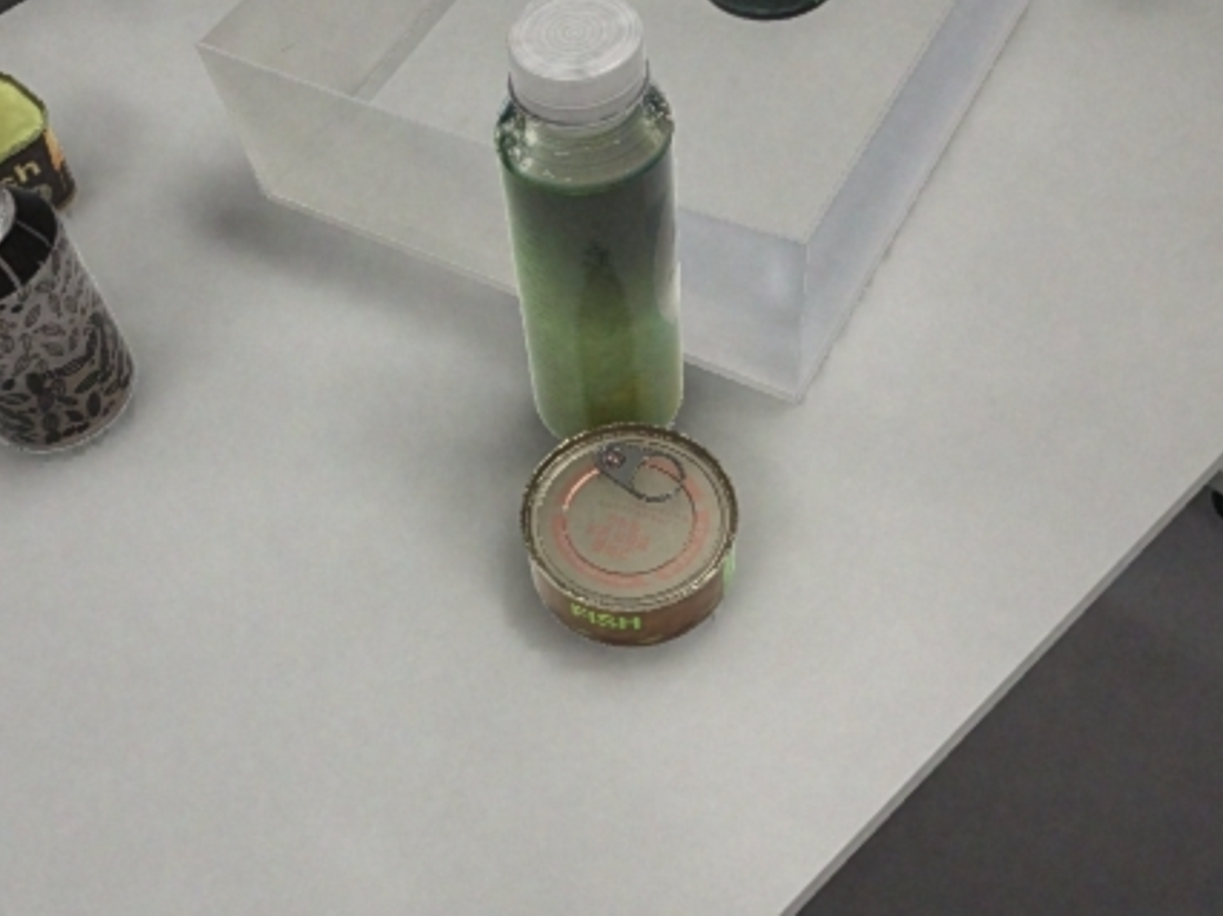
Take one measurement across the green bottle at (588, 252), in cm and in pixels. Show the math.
Actual span: about 5.4 cm
Opposite edges: (514, 258), (677, 245)
Span in pixels = sqrt((677 - 514)^2 + (258 - 245)^2) = 164 px
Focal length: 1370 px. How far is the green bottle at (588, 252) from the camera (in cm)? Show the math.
Distance = focal length * actual span / span in pixels = 1370 * 5.4 / 164 = 45.1 cm
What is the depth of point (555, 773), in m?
0.460
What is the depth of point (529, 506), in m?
0.486
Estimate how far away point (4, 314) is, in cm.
49.0
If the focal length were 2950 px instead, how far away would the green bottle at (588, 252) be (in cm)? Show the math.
Distance = focal length * actual span / span in pixels = 2950 * 5.4 / 164 = 97.1 cm
